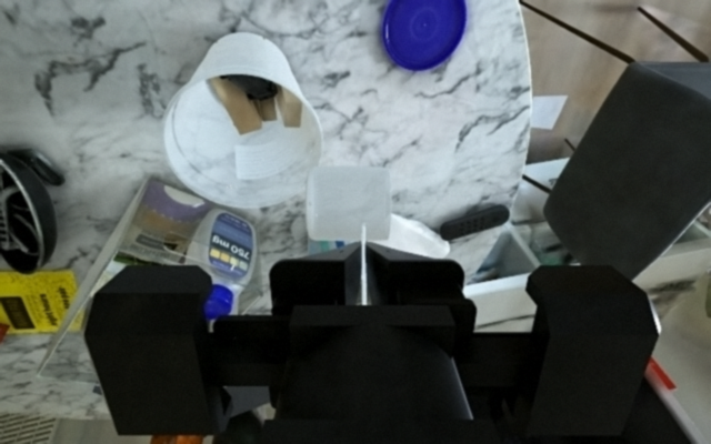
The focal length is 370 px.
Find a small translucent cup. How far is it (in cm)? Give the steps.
Position in the image: (360, 189)
Edges: (308, 235), (389, 235)
Size in pixels = 389 − 308 = 81 px
Physical size ≈ 4.7 cm
Depth = focal length × physical size / size in pixels = 370 × 4.7 / 81 = 21.5 cm
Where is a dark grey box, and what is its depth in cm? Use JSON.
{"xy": [638, 147], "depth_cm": 73.5}
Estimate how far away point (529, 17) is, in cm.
112.9
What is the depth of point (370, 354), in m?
0.10
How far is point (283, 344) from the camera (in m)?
0.14
